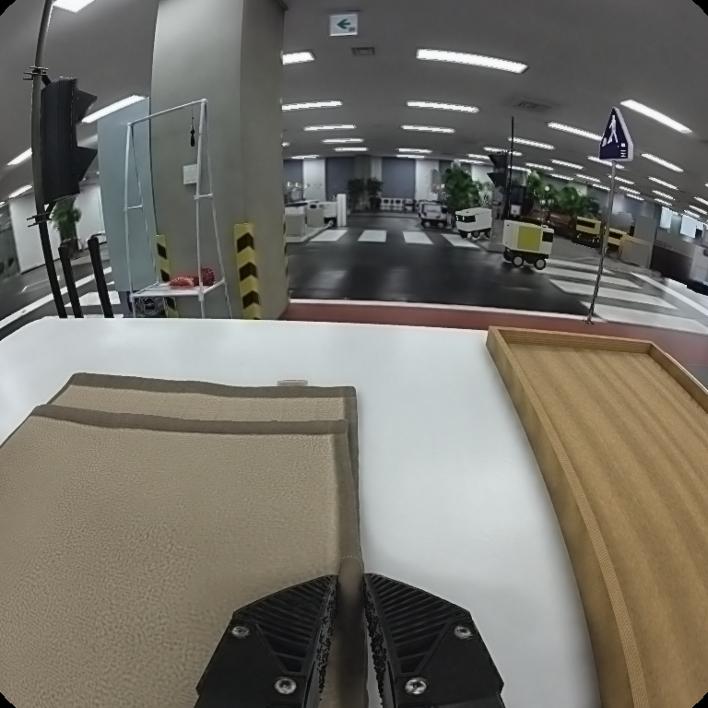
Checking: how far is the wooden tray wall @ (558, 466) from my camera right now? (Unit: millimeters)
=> approximately 181 millimeters
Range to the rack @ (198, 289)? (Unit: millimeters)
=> approximately 1784 millimeters
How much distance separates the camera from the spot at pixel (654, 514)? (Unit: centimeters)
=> approximately 14.3 centimeters
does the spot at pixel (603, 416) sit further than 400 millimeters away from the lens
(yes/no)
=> no
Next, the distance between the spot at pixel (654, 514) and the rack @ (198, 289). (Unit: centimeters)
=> approximately 203.1 centimeters
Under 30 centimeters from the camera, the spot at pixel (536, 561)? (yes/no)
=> yes
